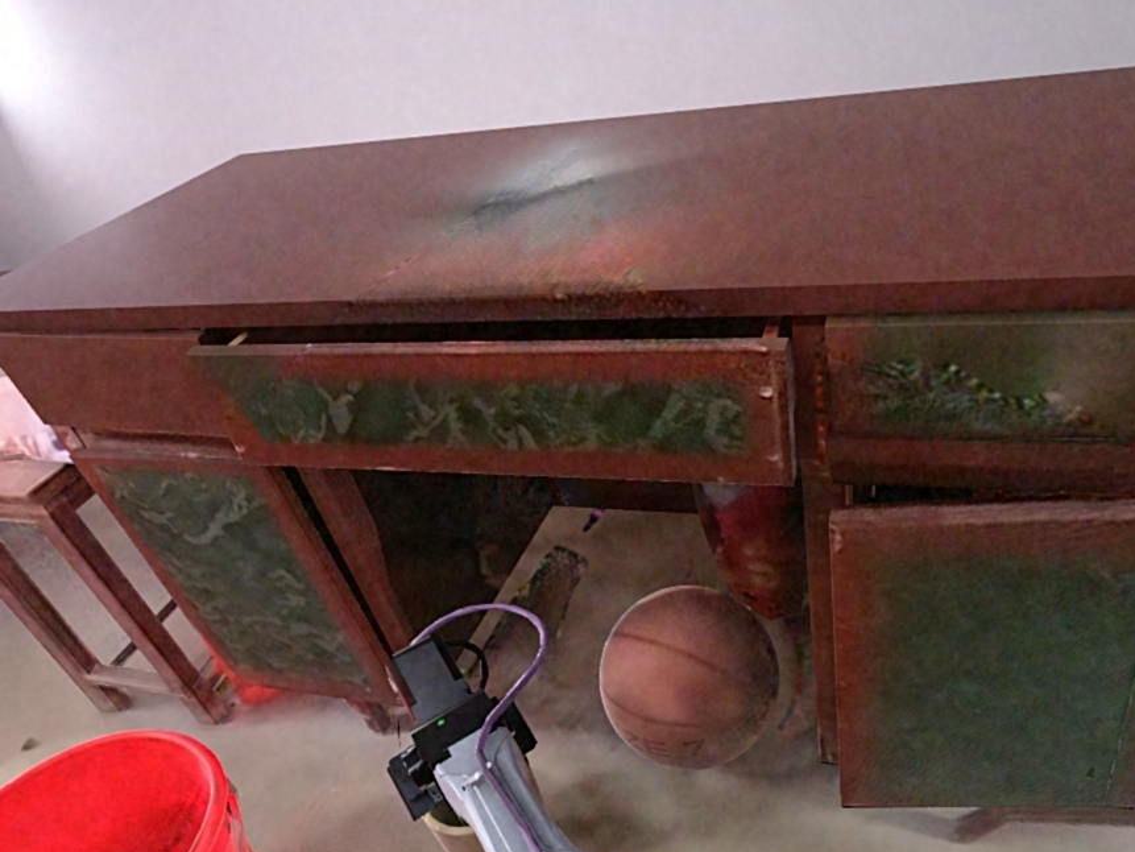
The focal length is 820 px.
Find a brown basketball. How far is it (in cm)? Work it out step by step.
Position in the image: (698, 712)
Endpoints: (690, 585), (690, 769)
Size in the image = 769 - 585 = 184 px
Actual size ≈ 22.3 cm
Depth = focal length · actual size / size in the image = 820 · 22.3 / 184 = 99.4 cm
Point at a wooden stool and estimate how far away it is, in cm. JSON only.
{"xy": [66, 487], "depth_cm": 103.7}
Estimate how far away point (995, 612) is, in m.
0.657
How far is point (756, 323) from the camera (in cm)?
79.2
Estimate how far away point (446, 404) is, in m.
0.651
